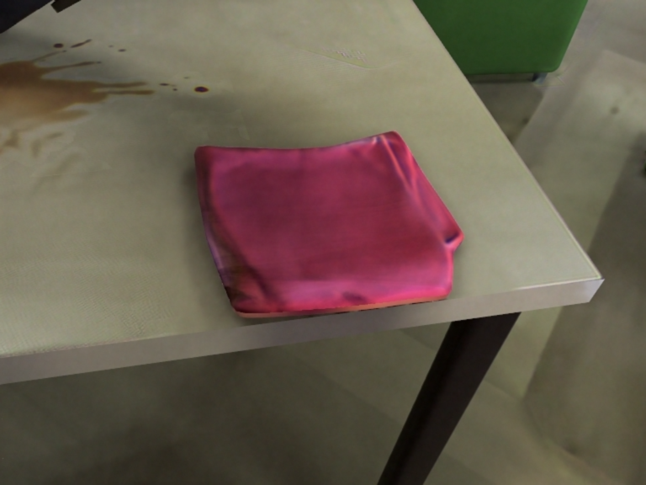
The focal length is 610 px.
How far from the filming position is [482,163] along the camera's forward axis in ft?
1.556

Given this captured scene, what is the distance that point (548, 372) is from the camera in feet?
4.102

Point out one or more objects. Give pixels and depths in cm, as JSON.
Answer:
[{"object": "pink cloth", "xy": [309, 219], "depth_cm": 40.0}]

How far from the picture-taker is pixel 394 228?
0.399 metres

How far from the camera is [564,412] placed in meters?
1.191

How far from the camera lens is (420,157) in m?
0.471

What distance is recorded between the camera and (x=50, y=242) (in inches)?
14.81

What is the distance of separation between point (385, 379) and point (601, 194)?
88.7 centimetres

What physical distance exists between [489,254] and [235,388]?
839 millimetres

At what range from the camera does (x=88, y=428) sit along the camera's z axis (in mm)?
1072

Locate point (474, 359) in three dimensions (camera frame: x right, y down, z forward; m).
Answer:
(0.135, 0.104, 0.542)

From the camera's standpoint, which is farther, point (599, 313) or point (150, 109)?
point (599, 313)

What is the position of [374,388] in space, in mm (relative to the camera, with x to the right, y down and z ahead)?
(101, 284, 1184)

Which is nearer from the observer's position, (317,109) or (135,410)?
(317,109)

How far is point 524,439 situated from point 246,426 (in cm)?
51.9

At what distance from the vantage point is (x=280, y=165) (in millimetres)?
433

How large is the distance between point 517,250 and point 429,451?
0.323m

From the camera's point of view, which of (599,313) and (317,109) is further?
(599,313)
